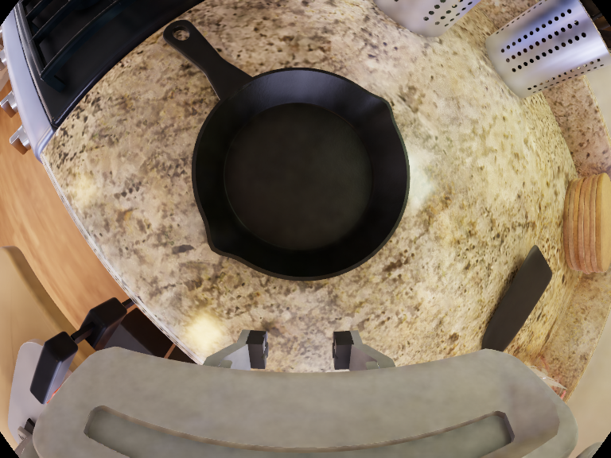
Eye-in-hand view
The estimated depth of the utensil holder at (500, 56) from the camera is 219 millimeters.
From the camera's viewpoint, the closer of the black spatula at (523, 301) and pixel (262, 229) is pixel (262, 229).
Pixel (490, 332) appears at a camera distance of 237 millimeters.
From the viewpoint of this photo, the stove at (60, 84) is 137 millimeters away.
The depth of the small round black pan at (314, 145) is 193 millimeters.
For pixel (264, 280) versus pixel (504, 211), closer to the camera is pixel (264, 280).
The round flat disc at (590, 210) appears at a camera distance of 215 millimeters.
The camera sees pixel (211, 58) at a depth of 150 millimeters.
